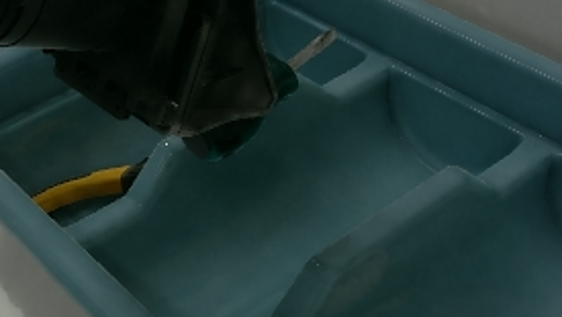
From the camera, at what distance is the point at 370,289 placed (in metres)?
0.47

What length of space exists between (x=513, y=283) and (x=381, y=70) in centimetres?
16.0

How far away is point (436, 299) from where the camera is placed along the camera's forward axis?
50.5 cm

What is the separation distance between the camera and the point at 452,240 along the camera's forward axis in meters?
0.50

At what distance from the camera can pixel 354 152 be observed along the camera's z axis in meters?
0.61

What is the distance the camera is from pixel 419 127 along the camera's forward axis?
0.61 meters

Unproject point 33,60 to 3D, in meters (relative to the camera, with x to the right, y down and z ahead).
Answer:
(-0.153, -0.061, 0.571)

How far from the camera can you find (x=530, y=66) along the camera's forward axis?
0.54 metres

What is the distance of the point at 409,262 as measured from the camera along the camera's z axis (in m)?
0.48

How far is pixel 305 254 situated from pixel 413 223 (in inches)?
4.09

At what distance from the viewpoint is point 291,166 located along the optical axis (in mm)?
580

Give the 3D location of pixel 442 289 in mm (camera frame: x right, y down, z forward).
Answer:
(85, 69, 508)

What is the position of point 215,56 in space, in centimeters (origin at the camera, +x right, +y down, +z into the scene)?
(-2.8, -4.3, 39.4)

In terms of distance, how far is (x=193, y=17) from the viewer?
0.35 meters
